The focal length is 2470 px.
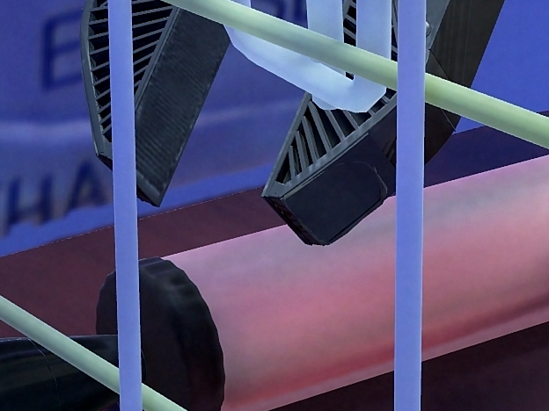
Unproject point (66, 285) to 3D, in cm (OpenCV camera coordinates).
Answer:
(-6.6, 2.6, 78.5)

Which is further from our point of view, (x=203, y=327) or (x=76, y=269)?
(x=76, y=269)

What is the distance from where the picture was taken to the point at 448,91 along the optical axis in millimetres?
222

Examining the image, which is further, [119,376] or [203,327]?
[203,327]

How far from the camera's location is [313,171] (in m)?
0.525

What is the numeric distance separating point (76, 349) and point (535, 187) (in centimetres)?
44.6

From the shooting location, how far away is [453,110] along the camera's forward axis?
0.728ft

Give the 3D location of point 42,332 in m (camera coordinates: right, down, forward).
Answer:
(-0.028, 0.015, 0.298)

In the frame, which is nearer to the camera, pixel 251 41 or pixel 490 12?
pixel 251 41

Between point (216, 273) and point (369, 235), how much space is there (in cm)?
5.1

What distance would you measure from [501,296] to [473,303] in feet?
0.035

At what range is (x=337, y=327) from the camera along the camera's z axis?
26.66 inches

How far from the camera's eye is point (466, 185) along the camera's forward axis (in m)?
0.723

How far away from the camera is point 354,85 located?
0.784 ft

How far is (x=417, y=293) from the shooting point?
22.9 cm

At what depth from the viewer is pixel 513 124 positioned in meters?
0.215

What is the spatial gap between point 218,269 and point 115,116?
15.85 inches
